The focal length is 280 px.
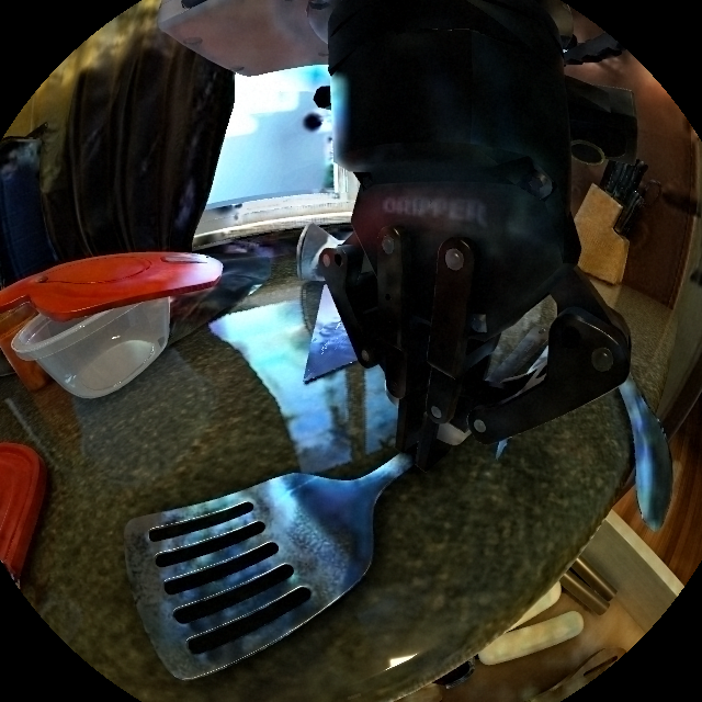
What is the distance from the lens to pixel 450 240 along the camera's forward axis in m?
0.07

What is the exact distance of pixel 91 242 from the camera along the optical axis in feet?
0.88

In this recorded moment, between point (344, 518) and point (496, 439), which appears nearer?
point (496, 439)

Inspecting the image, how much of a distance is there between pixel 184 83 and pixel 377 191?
477 millimetres

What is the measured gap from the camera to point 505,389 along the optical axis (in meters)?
0.09

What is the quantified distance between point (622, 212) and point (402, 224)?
0.67m

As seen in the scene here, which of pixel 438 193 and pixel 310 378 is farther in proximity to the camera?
pixel 310 378

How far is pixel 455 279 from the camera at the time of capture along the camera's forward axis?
70 millimetres

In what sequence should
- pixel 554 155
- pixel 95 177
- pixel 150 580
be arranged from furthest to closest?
pixel 95 177
pixel 150 580
pixel 554 155

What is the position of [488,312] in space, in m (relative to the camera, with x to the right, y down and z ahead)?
(0.039, -0.011, 0.072)

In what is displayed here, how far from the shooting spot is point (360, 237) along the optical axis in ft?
0.34

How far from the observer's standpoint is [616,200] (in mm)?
342

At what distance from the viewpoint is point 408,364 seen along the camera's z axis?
0.350 ft

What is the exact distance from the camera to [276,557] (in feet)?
0.29

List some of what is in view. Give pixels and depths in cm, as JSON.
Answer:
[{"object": "steel spatula", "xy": [303, 530], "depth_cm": 10.1}, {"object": "knife block", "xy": [608, 267], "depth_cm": 41.5}, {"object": "red rounded slab", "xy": [114, 275], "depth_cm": 15.9}]

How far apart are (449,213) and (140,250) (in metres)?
0.42

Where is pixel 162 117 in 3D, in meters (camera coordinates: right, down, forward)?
(-0.308, -0.382, 0.273)

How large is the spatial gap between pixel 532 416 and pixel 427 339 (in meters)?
0.05
